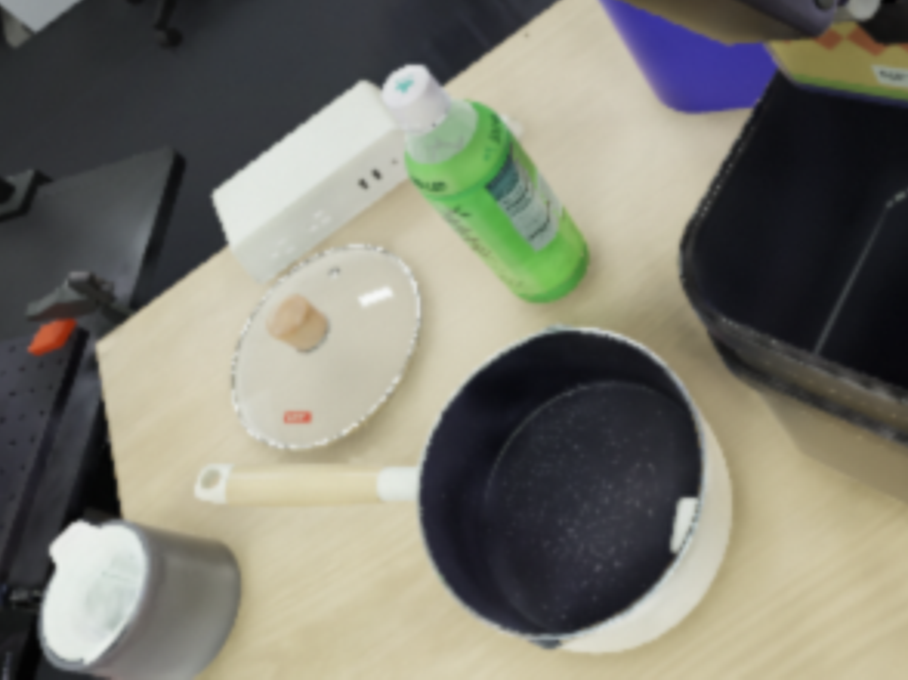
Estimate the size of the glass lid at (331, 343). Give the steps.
Real span ≈ 16.8 cm
Edge pixels: (247, 429), (407, 268)
Span in the image = √((407 − 247)² + (429 − 268)²) = 227 px
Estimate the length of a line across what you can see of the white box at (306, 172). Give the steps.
Real span ≈ 8.9 cm
Edge pixels: (282, 139), (344, 222)
Span in the image = √((344 − 282)² + (222 − 139)²) = 104 px
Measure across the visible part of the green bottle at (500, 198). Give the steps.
Real span ≈ 6.4 cm
Edge pixels: (457, 233), (536, 170)
Span in the image = √((536 − 457)² + (233 − 170)²) = 101 px
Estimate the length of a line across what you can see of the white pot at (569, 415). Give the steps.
Real span ≈ 14.5 cm
Edge pixels: (435, 574), (544, 328)
Span in the image = √((544 − 435)² + (574 − 328)²) = 269 px
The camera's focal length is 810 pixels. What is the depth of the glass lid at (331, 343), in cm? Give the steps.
Depth = focal length × real span ÷ span in the image = 810 × 16.8 ÷ 227 = 59.9 cm
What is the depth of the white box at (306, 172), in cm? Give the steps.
Depth = focal length × real span ÷ span in the image = 810 × 8.9 ÷ 104 = 69.3 cm
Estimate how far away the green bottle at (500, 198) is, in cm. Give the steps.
Depth = focal length × real span ÷ span in the image = 810 × 6.4 ÷ 101 = 51.3 cm
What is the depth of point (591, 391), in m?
0.528
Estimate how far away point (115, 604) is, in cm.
54.2
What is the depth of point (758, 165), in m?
0.339
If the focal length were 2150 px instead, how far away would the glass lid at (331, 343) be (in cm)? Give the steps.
Depth = focal length × real span ÷ span in the image = 2150 × 16.8 ÷ 227 = 159.1 cm
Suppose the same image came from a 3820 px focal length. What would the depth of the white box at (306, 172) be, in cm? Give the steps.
Depth = focal length × real span ÷ span in the image = 3820 × 8.9 ÷ 104 = 326.9 cm
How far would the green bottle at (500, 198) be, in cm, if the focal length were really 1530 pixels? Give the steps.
Depth = focal length × real span ÷ span in the image = 1530 × 6.4 ÷ 101 = 97.0 cm
